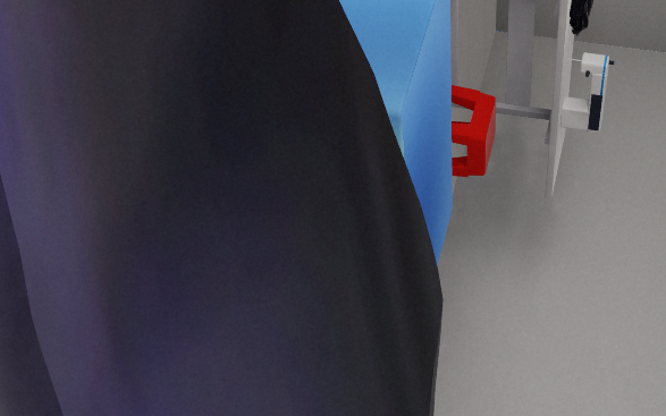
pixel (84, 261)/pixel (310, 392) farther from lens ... Pixel (310, 392)
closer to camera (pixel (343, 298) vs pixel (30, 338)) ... Pixel (30, 338)
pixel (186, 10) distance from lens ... 8.2 inches
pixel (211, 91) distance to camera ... 8.4 inches
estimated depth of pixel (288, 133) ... 9.0 inches
